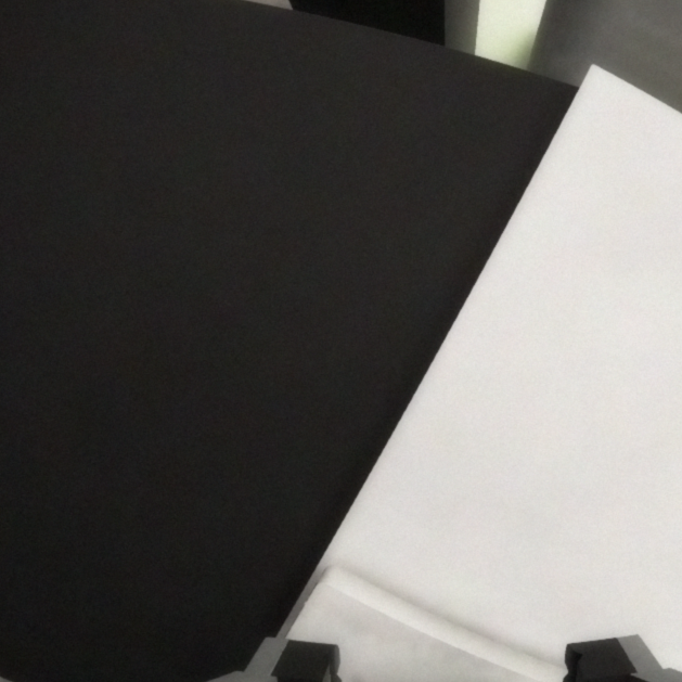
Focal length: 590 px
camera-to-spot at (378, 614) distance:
14.6 cm
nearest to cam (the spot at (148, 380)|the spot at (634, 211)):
The spot at (634, 211)
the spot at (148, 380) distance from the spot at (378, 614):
9.7 cm
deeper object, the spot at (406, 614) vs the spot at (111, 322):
The spot at (111, 322)
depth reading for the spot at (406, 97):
16.5 cm
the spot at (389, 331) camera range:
16.6 cm
